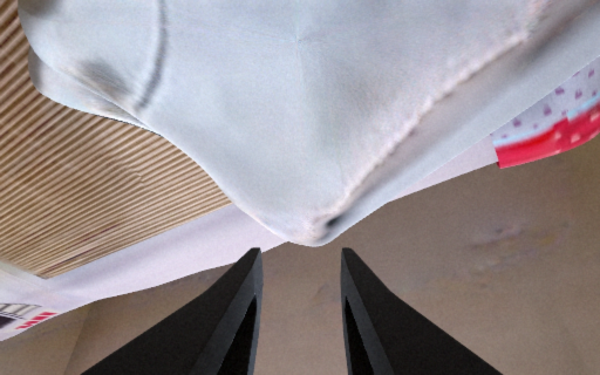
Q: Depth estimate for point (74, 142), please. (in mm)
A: About 372mm from the camera.
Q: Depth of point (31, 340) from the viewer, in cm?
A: Looks like 118.8cm.
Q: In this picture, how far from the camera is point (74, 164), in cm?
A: Point (74, 164) sits about 39.7cm away.
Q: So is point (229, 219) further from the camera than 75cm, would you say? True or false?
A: False
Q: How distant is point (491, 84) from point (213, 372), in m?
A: The distance is about 0.186m.
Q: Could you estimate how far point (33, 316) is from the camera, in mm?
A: About 741mm.
